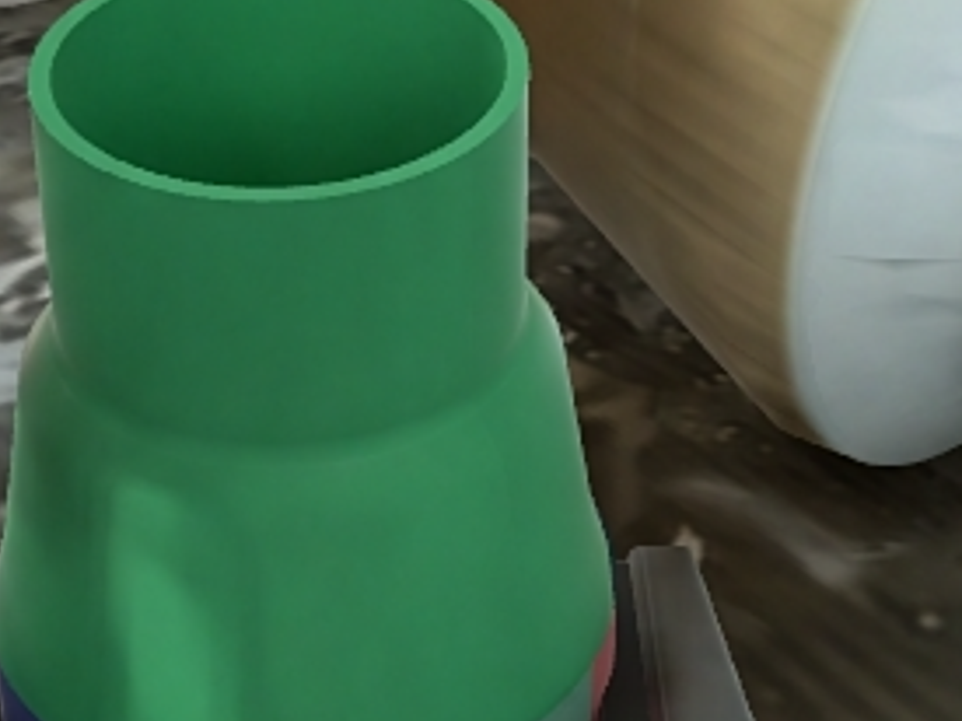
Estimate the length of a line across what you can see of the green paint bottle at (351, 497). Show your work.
True size ≈ 3.5 cm
Edge pixels: (7, 497), (590, 497)
Size in pixels = 590 - 7 = 583 px
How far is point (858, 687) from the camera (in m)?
0.217
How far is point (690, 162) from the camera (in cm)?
20.9
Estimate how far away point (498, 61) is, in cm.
14.8
